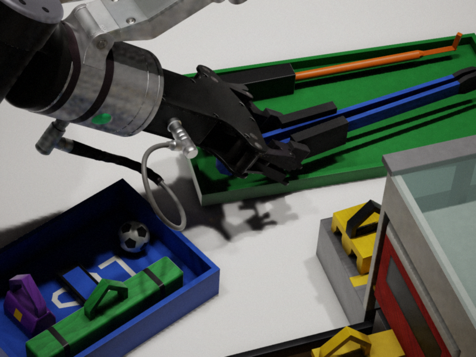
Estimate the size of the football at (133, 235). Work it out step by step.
Real size ~ 2.2 cm
Endpoints: (133, 220), (133, 252)
Size in the image = 252 - 220 = 32 px
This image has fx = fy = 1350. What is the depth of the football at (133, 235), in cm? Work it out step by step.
Distance from the camera = focal length * real size / size in the image = 1350 * 2.2 / 32 = 92.8 cm
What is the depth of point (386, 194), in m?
0.78
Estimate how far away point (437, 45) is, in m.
1.07
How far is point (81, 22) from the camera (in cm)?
79.8
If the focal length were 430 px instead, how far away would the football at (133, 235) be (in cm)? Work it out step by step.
Distance from the camera = focal length * real size / size in the image = 430 * 2.2 / 32 = 29.6 cm
